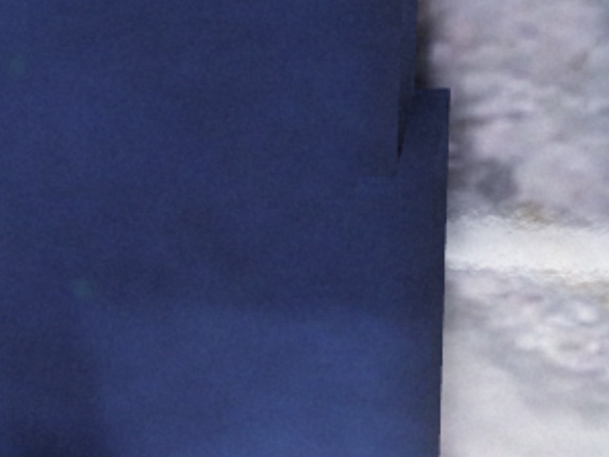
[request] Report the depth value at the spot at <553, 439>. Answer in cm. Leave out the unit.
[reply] 11.0
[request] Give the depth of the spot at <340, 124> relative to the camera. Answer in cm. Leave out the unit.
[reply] 8.8
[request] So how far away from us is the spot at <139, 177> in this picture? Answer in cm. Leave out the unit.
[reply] 9.1
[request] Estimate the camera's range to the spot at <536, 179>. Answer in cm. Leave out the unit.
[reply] 9.6
